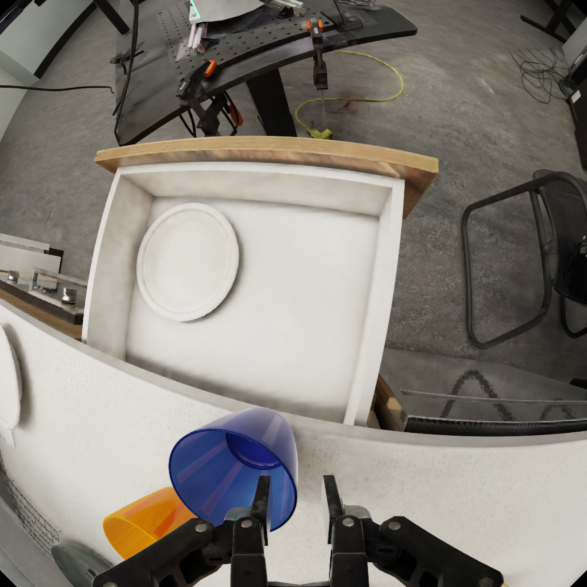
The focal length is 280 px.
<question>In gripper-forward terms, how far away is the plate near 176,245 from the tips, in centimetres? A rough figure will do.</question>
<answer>About 26 centimetres</answer>
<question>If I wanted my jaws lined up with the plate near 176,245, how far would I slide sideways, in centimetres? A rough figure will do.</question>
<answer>Left 18 centimetres</answer>
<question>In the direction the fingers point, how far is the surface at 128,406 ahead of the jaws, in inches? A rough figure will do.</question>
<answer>About 4 inches</answer>
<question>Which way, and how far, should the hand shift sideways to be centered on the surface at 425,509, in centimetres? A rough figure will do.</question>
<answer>Right 12 centimetres</answer>
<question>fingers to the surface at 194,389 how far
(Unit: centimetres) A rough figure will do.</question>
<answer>About 15 centimetres</answer>
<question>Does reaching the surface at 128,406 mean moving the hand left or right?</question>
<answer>Left</answer>
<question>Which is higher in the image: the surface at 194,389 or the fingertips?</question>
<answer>The surface at 194,389</answer>
